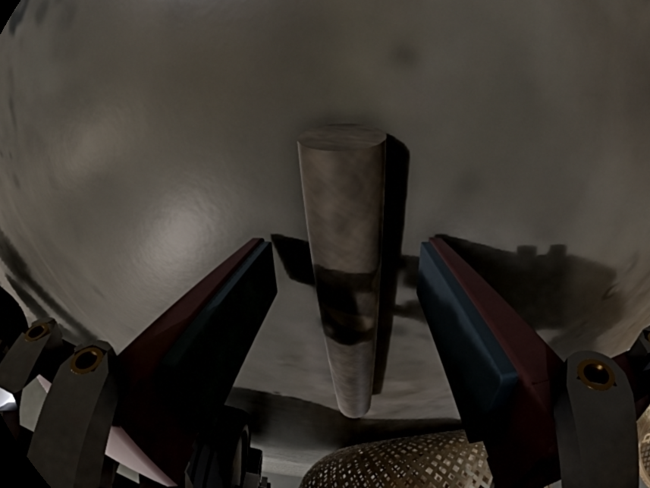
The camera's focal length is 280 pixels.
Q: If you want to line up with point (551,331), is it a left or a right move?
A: Going by the photo, right.
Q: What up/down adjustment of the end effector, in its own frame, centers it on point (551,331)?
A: Move the gripper 7 centimetres down.
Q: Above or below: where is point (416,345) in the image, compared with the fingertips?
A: Point (416,345) appears below the fingertips in the image.
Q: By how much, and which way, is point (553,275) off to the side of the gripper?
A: It comes to 10 centimetres to the right.
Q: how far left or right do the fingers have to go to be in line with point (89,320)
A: Around 24 centimetres to the left.
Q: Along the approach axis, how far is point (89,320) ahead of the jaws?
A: Around 4 centimetres forward.
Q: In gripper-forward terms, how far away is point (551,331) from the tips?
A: Something like 4 centimetres.
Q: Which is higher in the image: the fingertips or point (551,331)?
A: The fingertips are higher in the image.
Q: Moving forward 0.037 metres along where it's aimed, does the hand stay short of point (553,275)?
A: no
